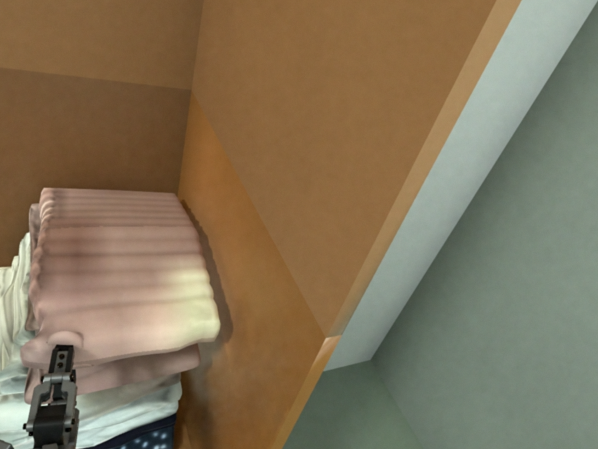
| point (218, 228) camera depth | 647 mm |
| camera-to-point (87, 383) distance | 593 mm |
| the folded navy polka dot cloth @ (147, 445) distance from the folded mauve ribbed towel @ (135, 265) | 449 mm |
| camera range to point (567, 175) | 1118 mm |
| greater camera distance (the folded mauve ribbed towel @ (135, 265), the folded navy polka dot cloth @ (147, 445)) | The folded navy polka dot cloth |
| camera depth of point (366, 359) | 1870 mm |
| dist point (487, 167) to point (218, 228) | 986 mm |
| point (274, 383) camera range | 486 mm |
